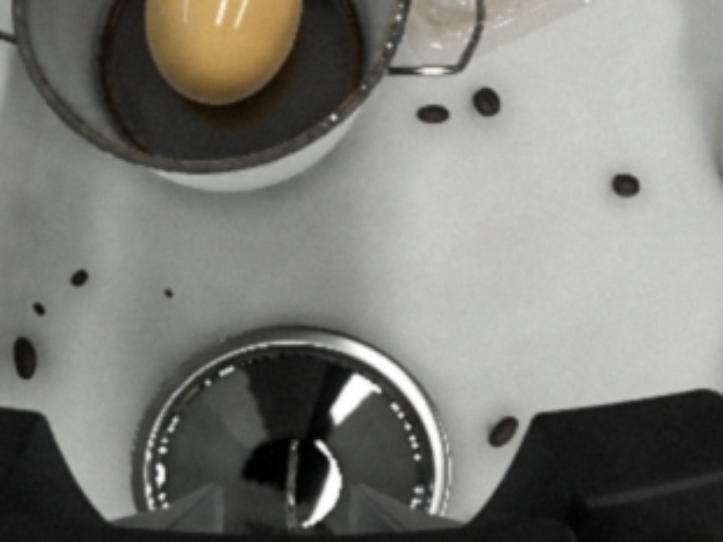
What is the distance between pixel <489, 419> and pixel <721, 54>, measured point to point, in inches?
6.2 inches
depth from camera for pixel <721, 54>
In inches, please.
8.5 inches
Give me the range from the camera to pixel <489, 419>. In inches, please.
8.2 inches
Please tell me the depth of pixel <535, 56> as seen from the camera. In inches, please.
8.2 inches
